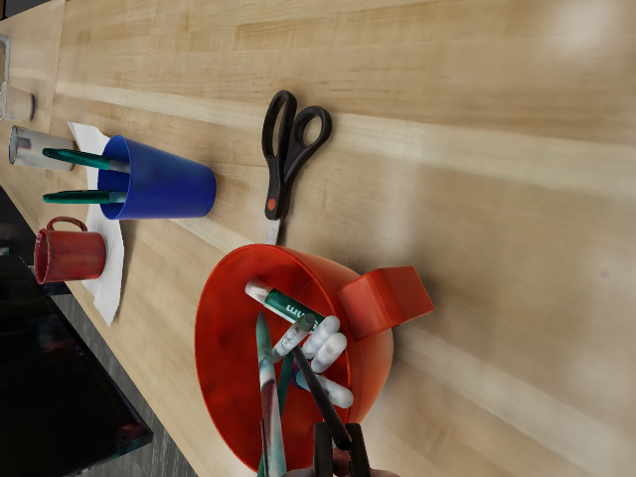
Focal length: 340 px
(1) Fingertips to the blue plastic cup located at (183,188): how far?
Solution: 28.0 centimeters
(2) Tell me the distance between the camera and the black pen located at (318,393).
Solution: 16.1 centimeters
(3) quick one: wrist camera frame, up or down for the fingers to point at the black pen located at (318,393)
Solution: up
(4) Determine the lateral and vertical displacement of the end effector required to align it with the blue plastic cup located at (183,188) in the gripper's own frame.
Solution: 14.4 centimeters left, 13.4 centimeters up
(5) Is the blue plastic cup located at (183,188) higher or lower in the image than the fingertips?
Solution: higher
